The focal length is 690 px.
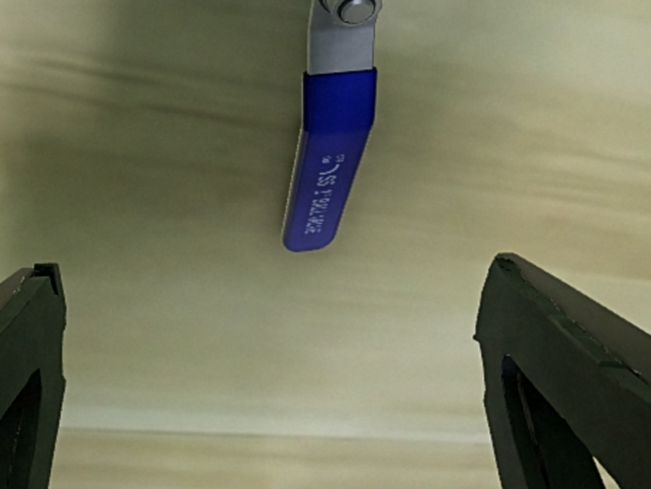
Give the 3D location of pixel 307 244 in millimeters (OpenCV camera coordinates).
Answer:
(-7, -1, 224)

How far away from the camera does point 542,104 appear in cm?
23.1

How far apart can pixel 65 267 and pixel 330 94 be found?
0.11m

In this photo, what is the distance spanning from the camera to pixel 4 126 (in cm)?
18.5

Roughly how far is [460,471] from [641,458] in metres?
0.26

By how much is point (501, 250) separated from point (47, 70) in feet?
0.54

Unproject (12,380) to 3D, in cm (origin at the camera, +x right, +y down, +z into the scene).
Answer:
(-3.5, 1.5, 7.7)

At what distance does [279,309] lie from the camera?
24.3 centimetres

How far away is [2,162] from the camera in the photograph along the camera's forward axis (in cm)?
19.0

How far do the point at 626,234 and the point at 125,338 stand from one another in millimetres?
184

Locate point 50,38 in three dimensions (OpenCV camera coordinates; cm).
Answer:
(-7.5, -5.6, 17.6)

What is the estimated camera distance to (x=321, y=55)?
0.15m

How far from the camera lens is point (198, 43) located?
188 millimetres

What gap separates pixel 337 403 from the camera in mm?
272

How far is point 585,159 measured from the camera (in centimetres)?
24.7

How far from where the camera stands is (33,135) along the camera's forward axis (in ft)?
0.62
